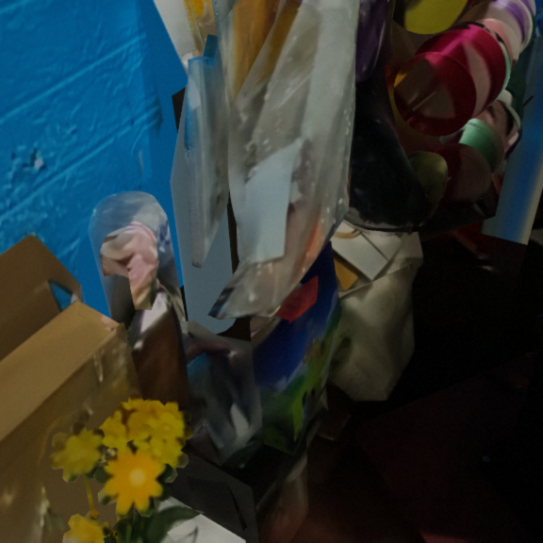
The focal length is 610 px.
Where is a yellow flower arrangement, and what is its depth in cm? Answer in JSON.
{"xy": [156, 443], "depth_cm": 56.6}
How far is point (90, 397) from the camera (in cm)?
56.1
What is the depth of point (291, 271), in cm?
56.7
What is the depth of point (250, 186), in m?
0.585
